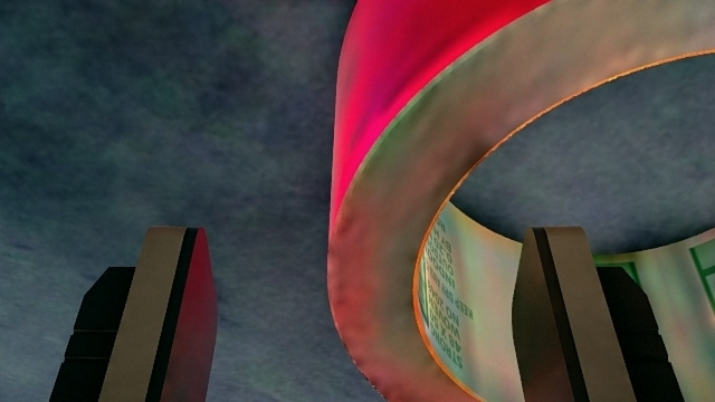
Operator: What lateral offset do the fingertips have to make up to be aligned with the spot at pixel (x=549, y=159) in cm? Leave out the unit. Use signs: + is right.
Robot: 3.4
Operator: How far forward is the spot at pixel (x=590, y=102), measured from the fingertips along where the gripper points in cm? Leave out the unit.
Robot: 4.5
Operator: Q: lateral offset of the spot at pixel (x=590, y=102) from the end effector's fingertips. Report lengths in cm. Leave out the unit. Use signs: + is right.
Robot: 4.0
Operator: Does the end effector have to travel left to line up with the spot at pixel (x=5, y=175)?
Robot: Yes
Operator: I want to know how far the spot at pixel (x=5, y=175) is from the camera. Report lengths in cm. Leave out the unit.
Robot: 16.3
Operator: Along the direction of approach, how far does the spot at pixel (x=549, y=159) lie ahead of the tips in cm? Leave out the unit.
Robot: 4.5
